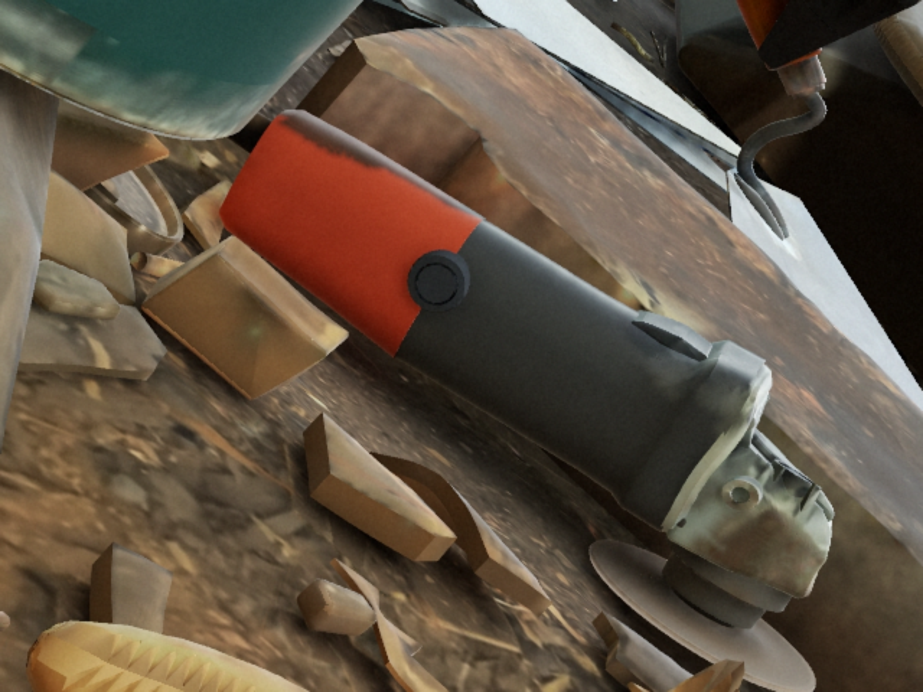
[INFO] the small block offcut @ (267, 323) distance from lens: 109.3 centimeters.
[INFO] the brown wedge offcut @ (401, 513) distance from lens: 106.6 centimeters.
[INFO] the steel trowel @ (537, 16) distance from lens: 162.2 centimeters.
[INFO] true width of the small block offcut @ (267, 323): 5.3 centimeters.
